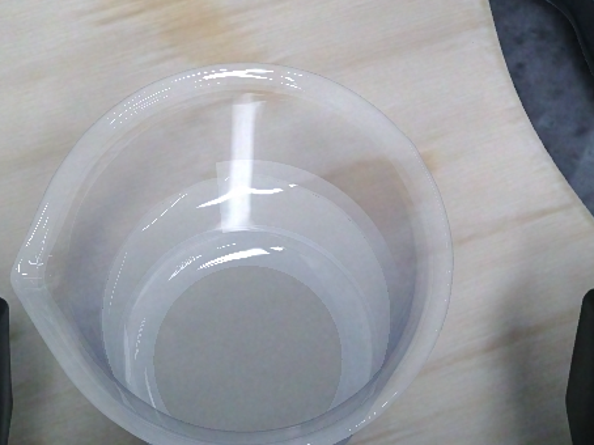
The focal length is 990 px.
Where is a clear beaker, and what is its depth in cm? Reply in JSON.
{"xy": [156, 296], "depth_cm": 14.4}
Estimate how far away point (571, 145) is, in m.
0.21
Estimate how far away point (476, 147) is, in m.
0.19
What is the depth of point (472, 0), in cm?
20.2
